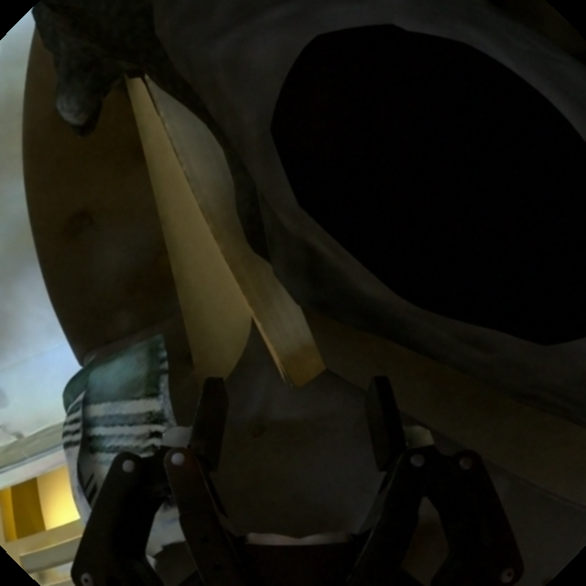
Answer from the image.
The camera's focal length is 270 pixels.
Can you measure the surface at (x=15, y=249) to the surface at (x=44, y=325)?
About 6.6 in.
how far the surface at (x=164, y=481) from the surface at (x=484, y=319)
4.2 in or so.
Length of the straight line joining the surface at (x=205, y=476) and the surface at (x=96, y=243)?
About 13.9 in.
